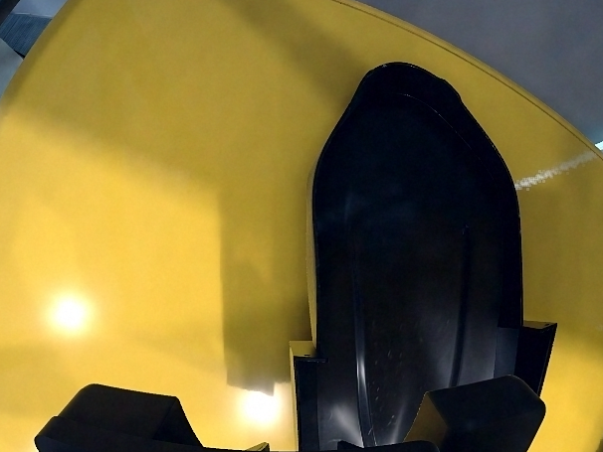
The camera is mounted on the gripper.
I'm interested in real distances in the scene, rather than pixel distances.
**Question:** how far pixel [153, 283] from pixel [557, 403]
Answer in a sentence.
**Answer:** My estimate is 32.5 centimeters.

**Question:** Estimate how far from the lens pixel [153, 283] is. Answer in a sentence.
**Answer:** It's about 17.7 centimeters away.

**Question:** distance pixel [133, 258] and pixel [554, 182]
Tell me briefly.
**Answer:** Best guess: 31.5 centimeters.

